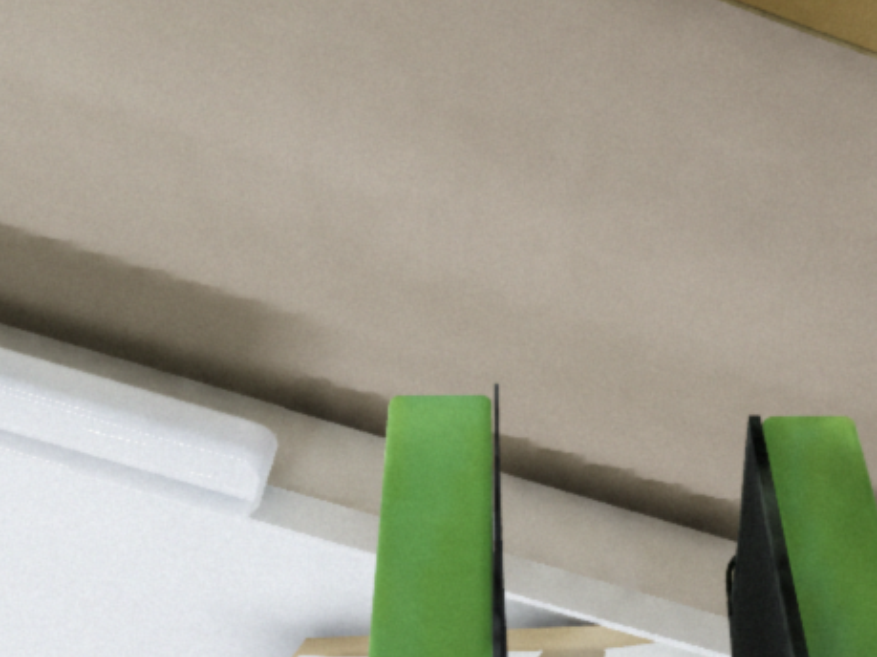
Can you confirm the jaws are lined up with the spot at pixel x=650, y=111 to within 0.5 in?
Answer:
no
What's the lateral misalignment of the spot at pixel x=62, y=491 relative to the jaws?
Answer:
left by 3.8 in
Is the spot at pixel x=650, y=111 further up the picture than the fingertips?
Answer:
yes
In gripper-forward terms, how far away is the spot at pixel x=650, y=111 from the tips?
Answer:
3.7 in
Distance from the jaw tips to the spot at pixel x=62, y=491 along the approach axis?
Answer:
4.4 in
